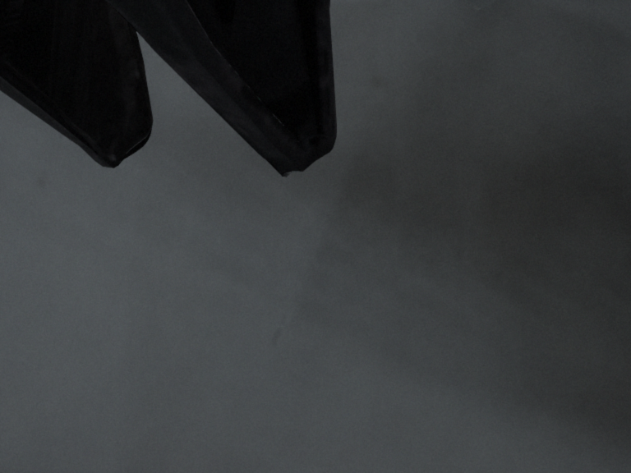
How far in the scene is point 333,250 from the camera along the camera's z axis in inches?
20.01

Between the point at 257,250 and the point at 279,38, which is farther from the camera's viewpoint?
the point at 257,250

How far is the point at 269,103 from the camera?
36.0cm

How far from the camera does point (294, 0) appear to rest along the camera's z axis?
0.363 metres

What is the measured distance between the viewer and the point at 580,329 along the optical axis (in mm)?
498

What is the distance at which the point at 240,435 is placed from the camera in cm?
49.4

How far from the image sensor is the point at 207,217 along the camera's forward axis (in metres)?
0.513

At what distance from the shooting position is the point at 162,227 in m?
0.513

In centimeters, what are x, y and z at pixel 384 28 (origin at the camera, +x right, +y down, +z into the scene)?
(1.7, -5.2, 52.8)

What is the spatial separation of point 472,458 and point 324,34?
15.5 centimetres

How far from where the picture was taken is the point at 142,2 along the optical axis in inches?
12.73

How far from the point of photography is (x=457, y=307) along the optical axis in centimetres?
50.2

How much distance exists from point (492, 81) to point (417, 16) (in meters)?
0.026

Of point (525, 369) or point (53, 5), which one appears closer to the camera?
point (53, 5)

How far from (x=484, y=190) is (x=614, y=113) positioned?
0.122ft

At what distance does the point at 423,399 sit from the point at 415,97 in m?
0.077

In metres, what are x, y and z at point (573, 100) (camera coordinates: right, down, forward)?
(0.063, -0.033, 0.518)

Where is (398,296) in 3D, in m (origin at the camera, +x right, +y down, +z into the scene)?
(0.020, 0.014, 0.504)

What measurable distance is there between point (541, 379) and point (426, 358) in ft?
0.089

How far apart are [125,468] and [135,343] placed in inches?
1.19
